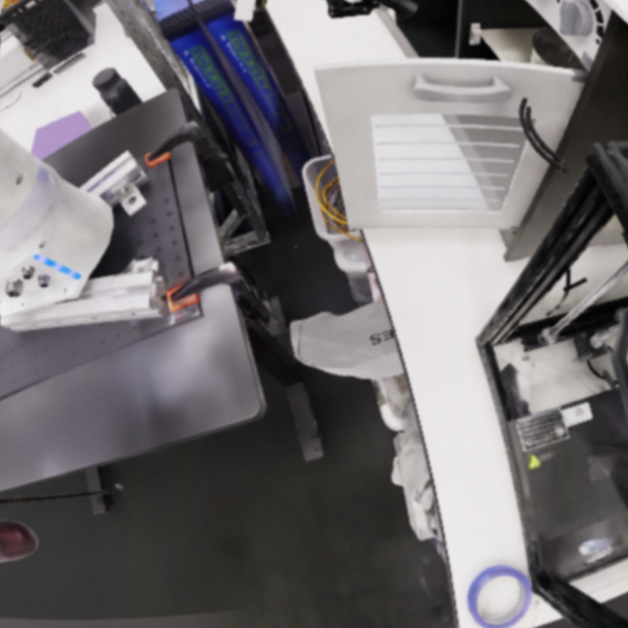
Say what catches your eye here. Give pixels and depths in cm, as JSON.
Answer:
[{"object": "long blue box", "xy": [271, 92], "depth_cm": 124.6}]

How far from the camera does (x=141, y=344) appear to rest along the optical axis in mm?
540

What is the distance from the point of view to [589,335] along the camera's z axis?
2.060ft

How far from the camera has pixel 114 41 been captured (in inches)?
54.94

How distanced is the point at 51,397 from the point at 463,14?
2.783ft

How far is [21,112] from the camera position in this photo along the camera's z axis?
136.9 cm

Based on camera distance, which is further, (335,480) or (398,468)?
(335,480)

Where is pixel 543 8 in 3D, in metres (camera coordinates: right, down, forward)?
(0.259, -0.345, 0.366)

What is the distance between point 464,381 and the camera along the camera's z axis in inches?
26.67

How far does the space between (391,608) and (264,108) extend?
1726 millimetres

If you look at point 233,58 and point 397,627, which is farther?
point 397,627

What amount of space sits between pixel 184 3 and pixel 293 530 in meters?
1.70

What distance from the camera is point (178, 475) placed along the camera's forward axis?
1554mm

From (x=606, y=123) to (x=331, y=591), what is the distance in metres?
1.54

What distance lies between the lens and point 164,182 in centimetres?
60.7

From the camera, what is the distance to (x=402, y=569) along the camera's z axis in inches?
52.46

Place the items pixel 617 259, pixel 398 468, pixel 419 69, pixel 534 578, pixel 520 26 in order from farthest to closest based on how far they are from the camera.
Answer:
pixel 398 468 → pixel 617 259 → pixel 520 26 → pixel 534 578 → pixel 419 69

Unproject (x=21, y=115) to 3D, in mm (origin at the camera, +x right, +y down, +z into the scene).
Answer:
(-1101, -851, 1361)
